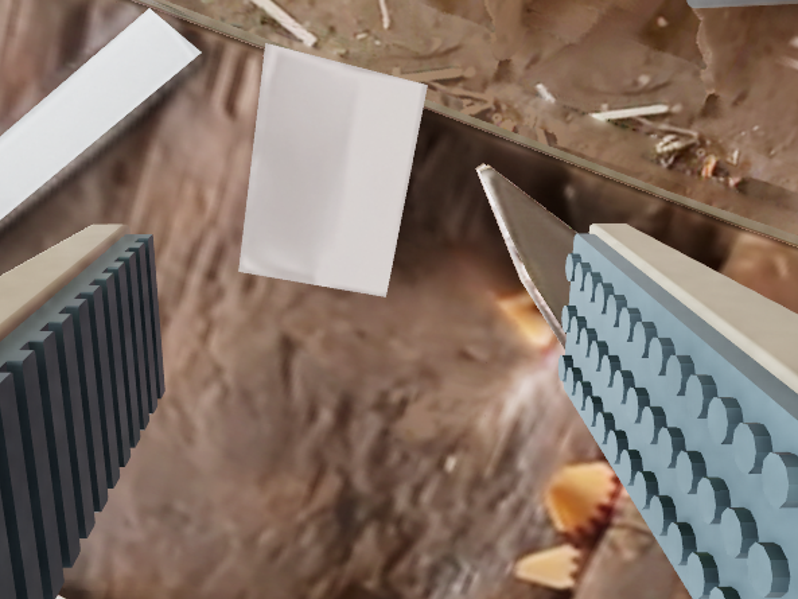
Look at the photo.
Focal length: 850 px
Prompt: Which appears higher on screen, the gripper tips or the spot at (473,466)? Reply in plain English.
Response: The gripper tips are higher in the photo.

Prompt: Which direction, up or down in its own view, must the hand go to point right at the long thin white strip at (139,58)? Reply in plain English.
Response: Up, in its own frame.

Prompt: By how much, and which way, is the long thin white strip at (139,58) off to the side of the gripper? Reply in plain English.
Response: 3.7 centimeters left or so.

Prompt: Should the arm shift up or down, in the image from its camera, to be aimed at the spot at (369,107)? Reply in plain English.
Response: Looks like up.

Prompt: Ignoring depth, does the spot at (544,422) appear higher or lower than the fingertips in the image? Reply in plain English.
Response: The spot at (544,422) is lower in the image.

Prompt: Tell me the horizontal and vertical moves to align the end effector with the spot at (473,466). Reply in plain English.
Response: The offset is 2.4 centimeters right and 5.3 centimeters down.

